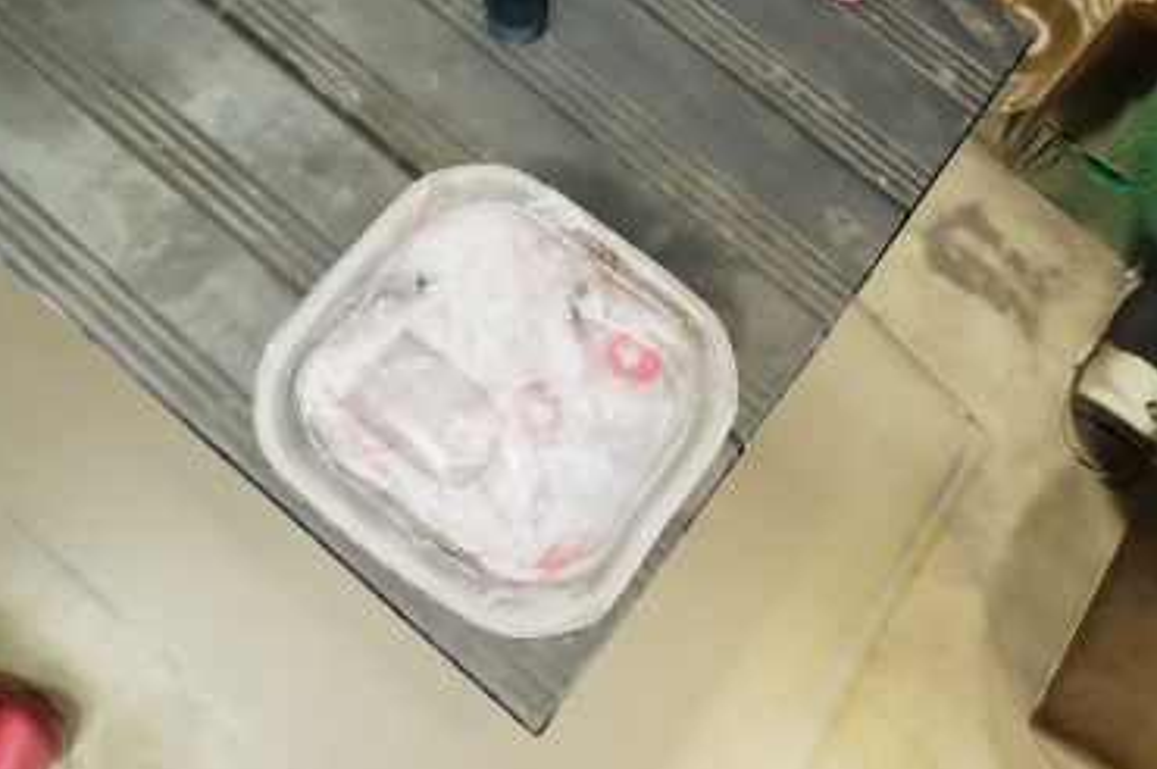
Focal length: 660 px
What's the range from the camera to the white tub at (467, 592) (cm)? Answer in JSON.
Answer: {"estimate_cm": 23}
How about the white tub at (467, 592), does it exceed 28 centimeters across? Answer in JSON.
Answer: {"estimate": false}
